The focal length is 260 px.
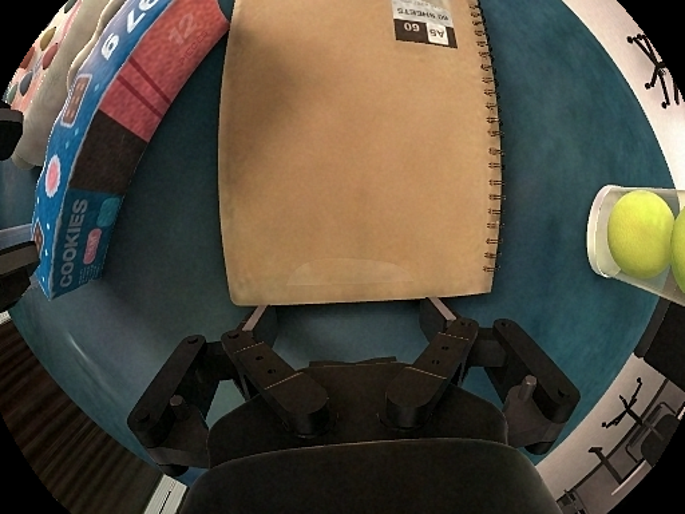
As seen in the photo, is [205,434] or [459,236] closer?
[205,434]

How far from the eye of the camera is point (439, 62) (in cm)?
10.6

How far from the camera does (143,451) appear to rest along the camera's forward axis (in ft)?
0.657

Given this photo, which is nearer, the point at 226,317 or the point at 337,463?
the point at 337,463

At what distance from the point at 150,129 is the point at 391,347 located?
205 millimetres

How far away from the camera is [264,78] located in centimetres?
10.8

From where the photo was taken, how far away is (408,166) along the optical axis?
12.0 cm

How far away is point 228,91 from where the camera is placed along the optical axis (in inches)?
4.31

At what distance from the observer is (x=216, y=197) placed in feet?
0.434

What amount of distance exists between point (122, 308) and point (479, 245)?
255mm

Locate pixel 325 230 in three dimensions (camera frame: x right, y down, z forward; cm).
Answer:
(-0.8, -1.3, 12.8)

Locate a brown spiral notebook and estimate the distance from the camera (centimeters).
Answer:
(339, 125), 11.5 centimeters

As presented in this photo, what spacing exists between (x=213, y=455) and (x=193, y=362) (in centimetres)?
4.5

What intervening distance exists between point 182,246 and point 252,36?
13.1 cm

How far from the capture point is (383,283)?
135mm

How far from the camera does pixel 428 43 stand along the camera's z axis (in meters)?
0.102

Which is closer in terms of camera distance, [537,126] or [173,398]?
[173,398]

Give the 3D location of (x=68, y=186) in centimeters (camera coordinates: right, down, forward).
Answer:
(-14.3, -3.7, 7.7)

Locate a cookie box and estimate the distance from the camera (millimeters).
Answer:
(83,161), 79 millimeters
